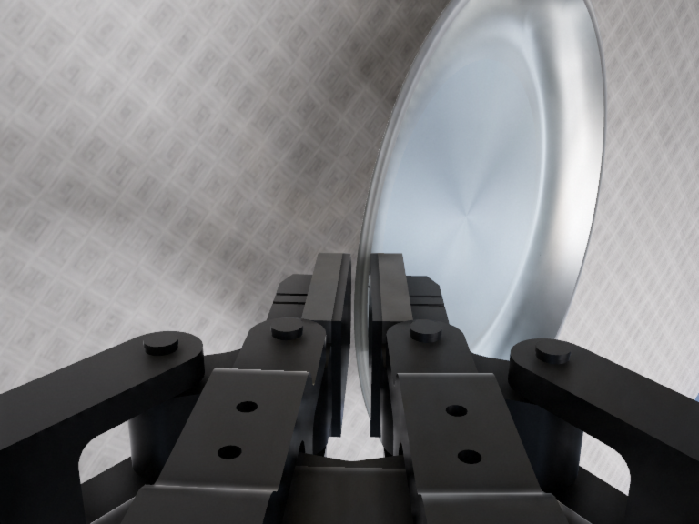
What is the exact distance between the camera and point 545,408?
105 millimetres

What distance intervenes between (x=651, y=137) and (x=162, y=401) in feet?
0.951

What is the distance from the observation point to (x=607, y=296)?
0.353 metres

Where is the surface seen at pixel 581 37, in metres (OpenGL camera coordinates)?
(0.069, 0.067, -0.227)

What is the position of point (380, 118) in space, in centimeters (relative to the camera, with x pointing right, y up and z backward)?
(1.0, 4.4, -23.5)

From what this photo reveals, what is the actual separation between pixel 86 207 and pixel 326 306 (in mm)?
84

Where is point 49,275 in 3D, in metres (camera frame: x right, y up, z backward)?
(-0.072, -0.003, -0.184)

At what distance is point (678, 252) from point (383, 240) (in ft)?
0.841

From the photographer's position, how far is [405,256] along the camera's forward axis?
19.3cm

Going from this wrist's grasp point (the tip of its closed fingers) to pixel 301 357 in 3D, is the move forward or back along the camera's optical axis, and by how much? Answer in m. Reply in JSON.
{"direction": "back", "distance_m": 0.046}

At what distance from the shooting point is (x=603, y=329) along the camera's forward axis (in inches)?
14.16

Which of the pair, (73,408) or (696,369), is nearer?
(73,408)

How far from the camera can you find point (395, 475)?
0.085 meters

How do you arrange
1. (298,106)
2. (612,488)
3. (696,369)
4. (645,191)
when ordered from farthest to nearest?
(696,369), (645,191), (298,106), (612,488)

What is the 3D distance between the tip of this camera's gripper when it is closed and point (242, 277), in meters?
0.072

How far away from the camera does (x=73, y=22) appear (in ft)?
0.559

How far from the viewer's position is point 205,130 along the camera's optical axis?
7.83 inches

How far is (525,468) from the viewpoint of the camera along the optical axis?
3.01 inches

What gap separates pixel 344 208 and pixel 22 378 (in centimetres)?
10.4

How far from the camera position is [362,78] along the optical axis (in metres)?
0.226

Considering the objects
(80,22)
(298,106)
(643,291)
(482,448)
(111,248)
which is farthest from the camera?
(643,291)

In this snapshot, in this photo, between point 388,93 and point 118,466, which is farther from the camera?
point 388,93

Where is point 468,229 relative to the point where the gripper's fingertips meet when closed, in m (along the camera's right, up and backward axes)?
(0.032, 0.019, -0.064)

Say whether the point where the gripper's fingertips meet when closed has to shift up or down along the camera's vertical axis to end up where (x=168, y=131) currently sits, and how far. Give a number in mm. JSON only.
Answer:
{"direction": "up", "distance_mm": 43}

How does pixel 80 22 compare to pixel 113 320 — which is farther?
pixel 113 320

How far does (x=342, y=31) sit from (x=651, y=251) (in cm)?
21.8
